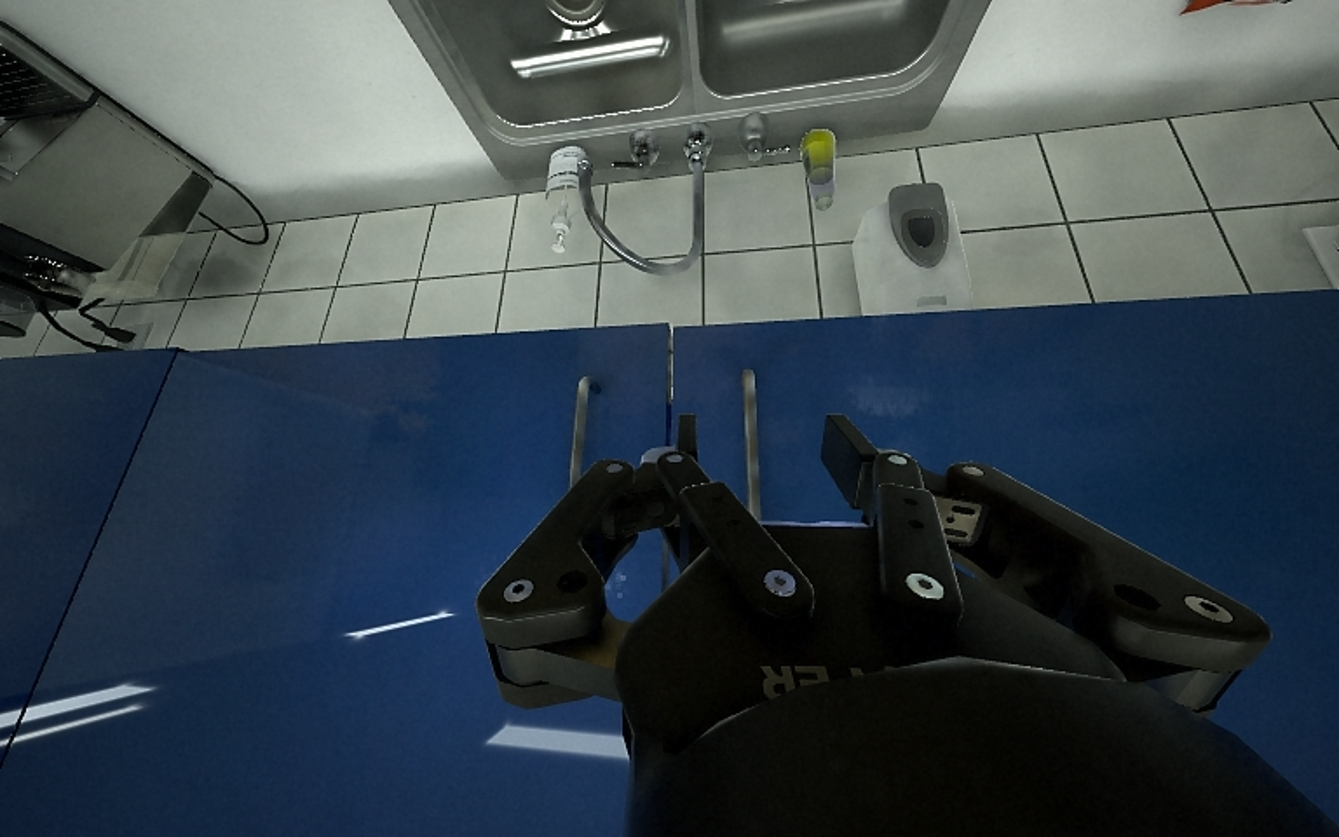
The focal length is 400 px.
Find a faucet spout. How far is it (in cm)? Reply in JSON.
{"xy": [611, 241], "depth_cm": 56.7}
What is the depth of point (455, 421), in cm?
30.0
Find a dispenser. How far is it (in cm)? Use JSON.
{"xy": [928, 208], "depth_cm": 58.7}
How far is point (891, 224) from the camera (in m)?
0.602
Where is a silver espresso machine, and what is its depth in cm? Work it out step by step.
Pixel: (119, 224)
Edges: (44, 256), (141, 120)
Size in pixels = √((141 − 44)² + (256 − 120)²) = 167 px
Physical size ≈ 30.0 cm
Depth = focal length × physical size / size in pixels = 400 × 30.0 / 167 = 71.9 cm
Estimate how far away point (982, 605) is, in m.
0.074
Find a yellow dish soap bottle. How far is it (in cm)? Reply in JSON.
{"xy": [822, 164], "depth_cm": 70.0}
